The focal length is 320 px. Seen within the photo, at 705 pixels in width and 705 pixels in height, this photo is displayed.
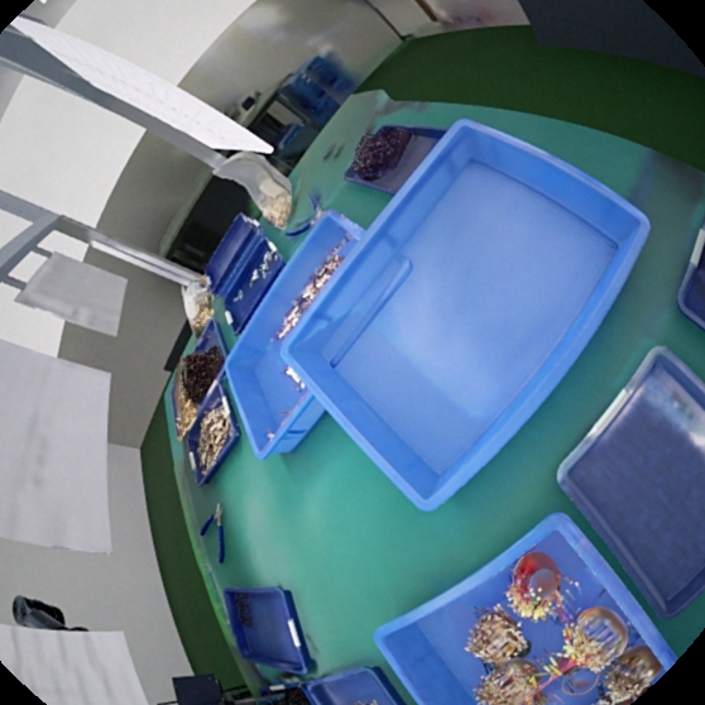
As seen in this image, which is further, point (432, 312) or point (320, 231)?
point (320, 231)

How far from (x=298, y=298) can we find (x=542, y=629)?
0.625 metres

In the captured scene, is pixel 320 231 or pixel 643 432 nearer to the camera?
pixel 643 432

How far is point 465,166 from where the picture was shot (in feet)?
1.126

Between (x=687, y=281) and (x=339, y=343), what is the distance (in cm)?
41.4

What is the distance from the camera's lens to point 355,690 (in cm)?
27.6

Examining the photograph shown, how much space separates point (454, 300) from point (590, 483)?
24.5 centimetres

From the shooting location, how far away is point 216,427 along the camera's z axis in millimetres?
664

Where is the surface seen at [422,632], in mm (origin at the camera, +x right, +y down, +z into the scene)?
(88, 332, 269)

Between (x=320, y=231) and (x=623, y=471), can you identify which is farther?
(x=320, y=231)

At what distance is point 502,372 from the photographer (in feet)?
1.027

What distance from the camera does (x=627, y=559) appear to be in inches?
6.35

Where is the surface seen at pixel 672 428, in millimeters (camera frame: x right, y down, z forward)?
(298, 72, 182)

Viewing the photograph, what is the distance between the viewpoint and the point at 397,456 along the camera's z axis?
0.320 m

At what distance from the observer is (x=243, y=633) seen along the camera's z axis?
44.1 centimetres

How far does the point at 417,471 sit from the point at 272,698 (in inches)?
18.23

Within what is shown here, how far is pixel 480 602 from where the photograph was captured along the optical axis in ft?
0.814

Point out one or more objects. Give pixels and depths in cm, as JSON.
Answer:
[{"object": "empty light blue crate", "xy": [522, 260], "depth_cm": 31.1}, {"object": "tray", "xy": [662, 456], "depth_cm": 18.2}]
